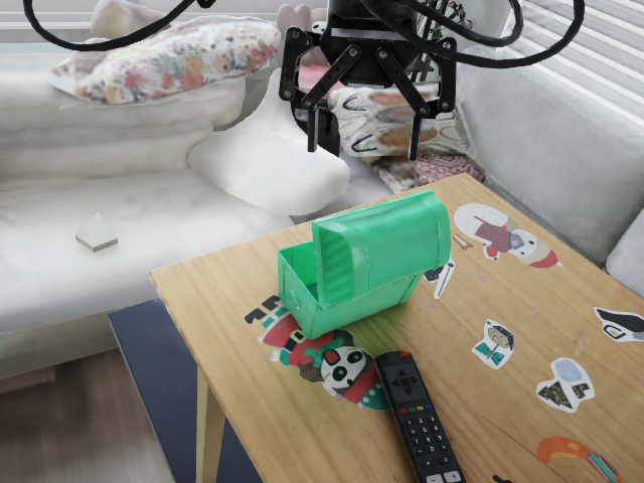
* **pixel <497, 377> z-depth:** 0.47 metres
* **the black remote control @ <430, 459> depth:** 0.38 metres
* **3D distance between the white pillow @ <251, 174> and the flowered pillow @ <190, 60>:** 0.37 metres
